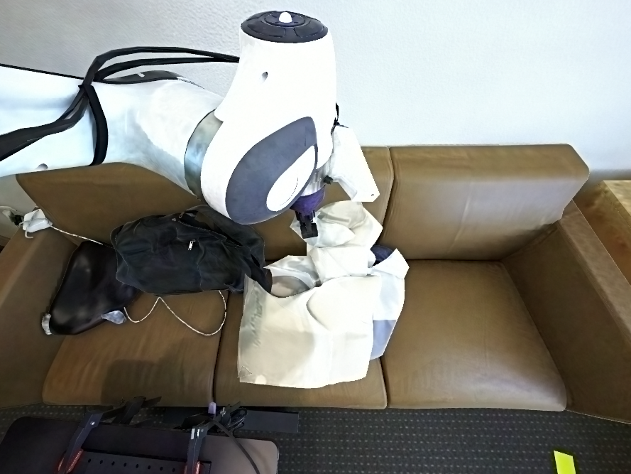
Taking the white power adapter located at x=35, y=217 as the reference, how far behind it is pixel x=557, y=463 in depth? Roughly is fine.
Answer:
Roughly 0.37 m.
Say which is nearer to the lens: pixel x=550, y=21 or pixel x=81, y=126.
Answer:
Pixel x=81, y=126.
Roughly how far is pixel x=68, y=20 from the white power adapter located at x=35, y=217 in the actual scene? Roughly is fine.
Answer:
Roughly 0.68 m.
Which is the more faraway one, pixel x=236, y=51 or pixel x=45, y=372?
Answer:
Pixel x=45, y=372.
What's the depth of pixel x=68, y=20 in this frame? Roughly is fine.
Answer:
Roughly 0.43 m.
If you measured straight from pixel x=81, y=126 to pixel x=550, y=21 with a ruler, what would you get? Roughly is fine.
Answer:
Roughly 0.81 m.
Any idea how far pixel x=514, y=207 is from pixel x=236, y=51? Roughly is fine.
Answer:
Roughly 0.93 m.
